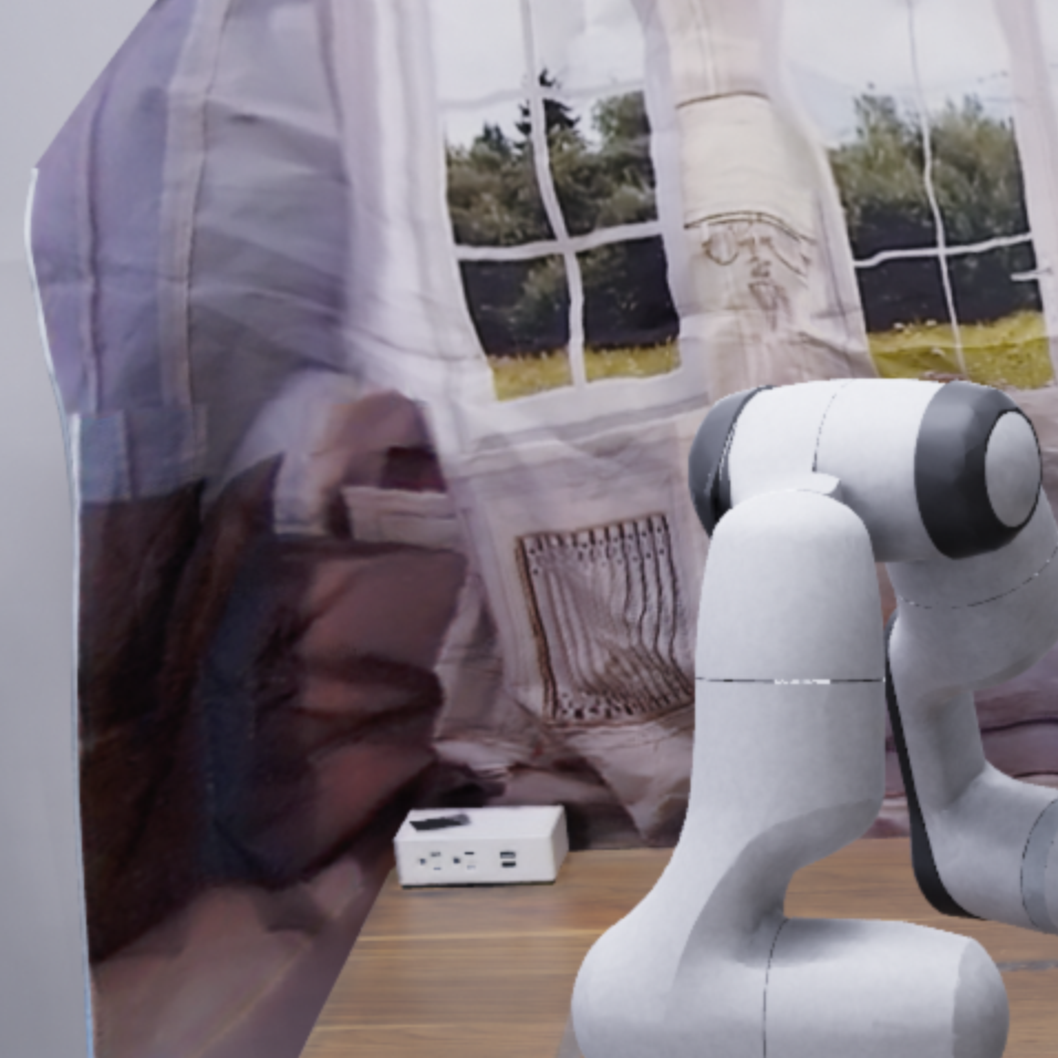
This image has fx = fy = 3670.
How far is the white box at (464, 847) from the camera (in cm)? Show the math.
Real span ≈ 15.4 cm
Edge pixels: (394, 850), (568, 844)
Span in the image = √((568 - 394)² + (850 - 844)²) = 174 px
Depth = focal length · real span / span in the image = 3670 · 15.4 / 174 = 324.8 cm
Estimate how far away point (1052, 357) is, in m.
3.011
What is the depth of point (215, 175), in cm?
307.2
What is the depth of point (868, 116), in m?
2.994
